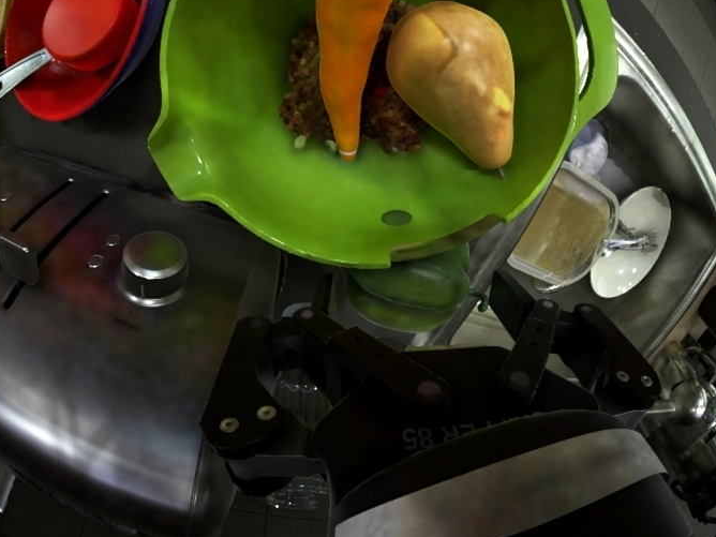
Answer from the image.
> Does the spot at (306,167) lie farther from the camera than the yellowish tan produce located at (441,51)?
yes
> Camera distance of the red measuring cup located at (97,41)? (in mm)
99 millimeters
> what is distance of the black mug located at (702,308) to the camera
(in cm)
36 centimeters
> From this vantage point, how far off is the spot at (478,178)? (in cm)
17 centimeters
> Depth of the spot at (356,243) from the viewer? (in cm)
17 centimeters
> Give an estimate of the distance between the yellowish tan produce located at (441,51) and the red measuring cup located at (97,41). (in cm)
18 centimeters
